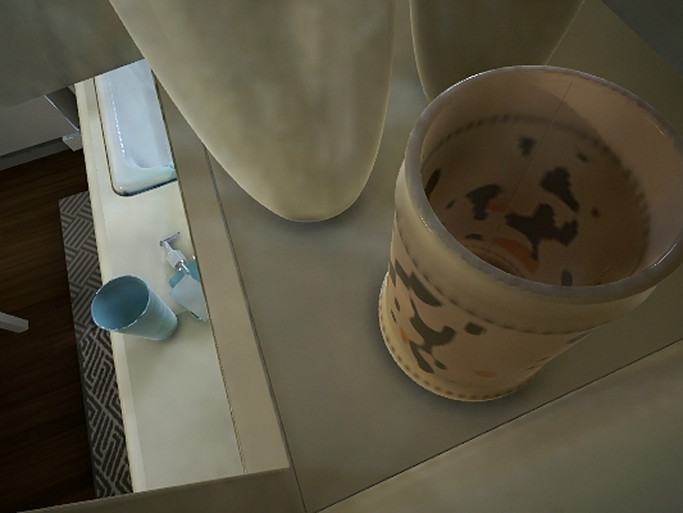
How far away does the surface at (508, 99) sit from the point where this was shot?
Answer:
12 cm
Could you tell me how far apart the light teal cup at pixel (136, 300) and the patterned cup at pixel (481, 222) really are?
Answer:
68 cm
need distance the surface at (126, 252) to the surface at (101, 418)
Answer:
108 cm
